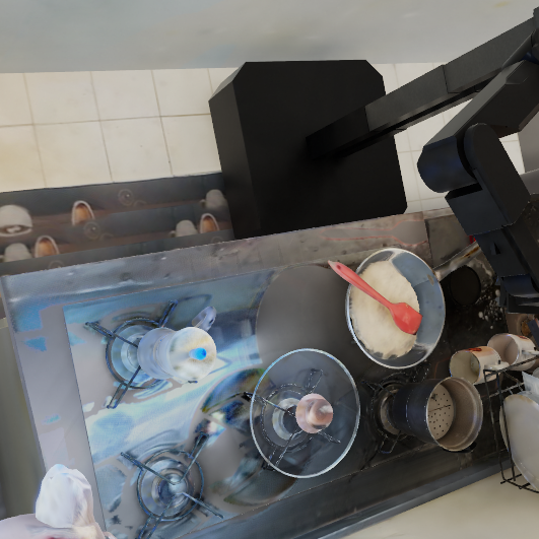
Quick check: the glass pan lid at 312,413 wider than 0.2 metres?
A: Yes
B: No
A
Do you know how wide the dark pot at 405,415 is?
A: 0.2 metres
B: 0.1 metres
A
